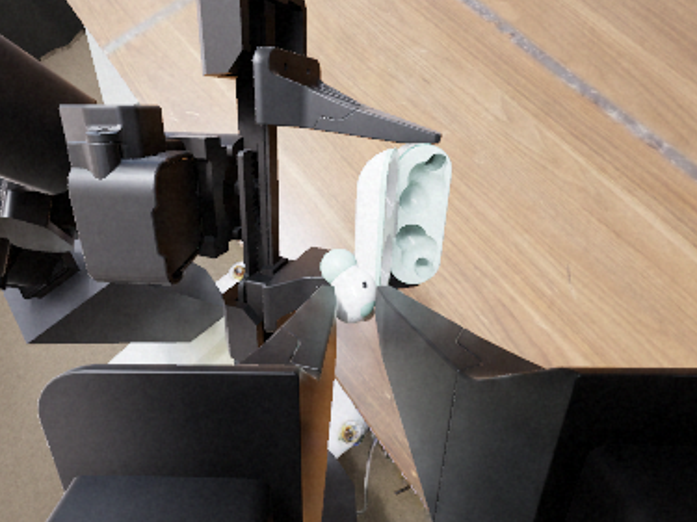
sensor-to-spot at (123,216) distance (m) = 0.114
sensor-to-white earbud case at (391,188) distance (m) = 0.148
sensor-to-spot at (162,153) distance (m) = 0.135
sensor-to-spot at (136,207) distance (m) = 0.113
